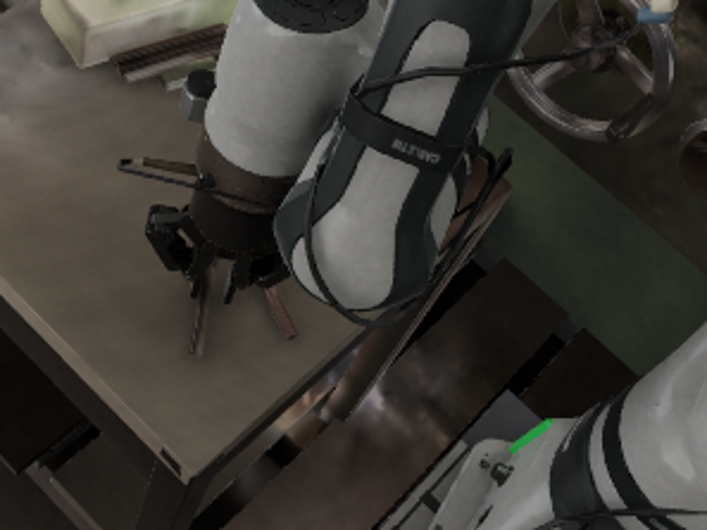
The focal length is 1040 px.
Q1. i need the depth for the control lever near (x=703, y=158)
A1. 114.3cm

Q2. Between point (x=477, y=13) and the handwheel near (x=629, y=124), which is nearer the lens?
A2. point (x=477, y=13)

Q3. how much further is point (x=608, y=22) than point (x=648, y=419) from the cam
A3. 51.5cm

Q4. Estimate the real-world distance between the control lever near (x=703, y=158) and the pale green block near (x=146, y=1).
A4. 61.0cm

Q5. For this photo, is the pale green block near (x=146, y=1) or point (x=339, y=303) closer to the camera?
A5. point (x=339, y=303)

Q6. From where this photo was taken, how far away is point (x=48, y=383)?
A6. 130.0cm

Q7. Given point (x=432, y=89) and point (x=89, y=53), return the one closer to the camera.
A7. point (x=432, y=89)

